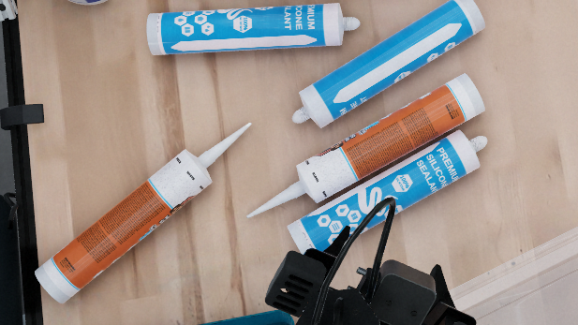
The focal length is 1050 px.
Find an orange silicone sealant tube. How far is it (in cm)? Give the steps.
Pixel: (438, 103)
Edge pixels: (246, 217), (477, 90)
Size in the image = √((477 − 246)² + (217 − 90)²) = 264 px
Physical size ≈ 29.2 cm
Depth = focal length × physical size ÷ size in the image = 1050 × 29.2 ÷ 264 = 116.1 cm
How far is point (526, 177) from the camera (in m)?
1.18
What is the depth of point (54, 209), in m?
1.22
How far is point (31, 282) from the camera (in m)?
1.21
